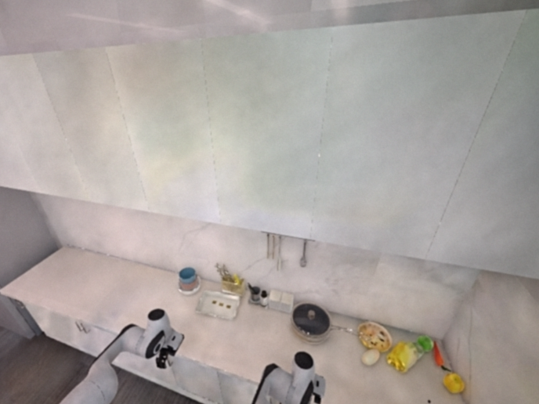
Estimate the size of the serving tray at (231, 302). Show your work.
Actual span ~ 29.4 cm
Edge pixels: (199, 300), (237, 308)
Apparent span = sqrt((237 - 199)**2 + (308 - 300)**2) = 39 px
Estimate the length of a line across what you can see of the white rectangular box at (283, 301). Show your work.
Actual span ~ 17.2 cm
Edge pixels: (268, 298), (292, 304)
Apparent span = sqrt((292 - 268)**2 + (304 - 298)**2) = 25 px
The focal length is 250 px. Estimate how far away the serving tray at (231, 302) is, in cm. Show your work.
Distance = focal length * actual span / apparent span = 250 * 29.4 / 39 = 188.5 cm
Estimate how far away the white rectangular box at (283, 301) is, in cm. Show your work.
Distance = focal length * actual span / apparent span = 250 * 17.2 / 25 = 172.0 cm
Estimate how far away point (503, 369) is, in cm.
106.9
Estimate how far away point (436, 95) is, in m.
0.700
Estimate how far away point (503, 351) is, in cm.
108.1
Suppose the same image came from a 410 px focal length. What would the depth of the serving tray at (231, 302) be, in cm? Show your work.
Distance = focal length * actual span / apparent span = 410 * 29.4 / 39 = 309.1 cm
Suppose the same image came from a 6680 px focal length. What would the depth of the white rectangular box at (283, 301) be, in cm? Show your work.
Distance = focal length * actual span / apparent span = 6680 * 17.2 / 25 = 4595.8 cm
